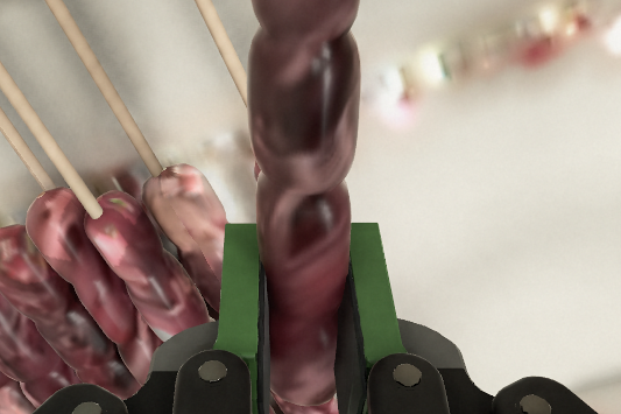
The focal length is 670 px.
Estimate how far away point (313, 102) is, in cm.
10.5
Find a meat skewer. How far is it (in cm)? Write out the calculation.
Location: (304, 184)
Endpoints: (249, 138), (357, 138)
Size in pixels = 357 - 249 = 108 px
Physical size ≈ 1.9 cm
Distance = focal length · physical size / size in pixels = 670 · 1.9 / 108 = 11.8 cm
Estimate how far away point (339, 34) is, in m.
0.10
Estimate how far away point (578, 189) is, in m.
0.23
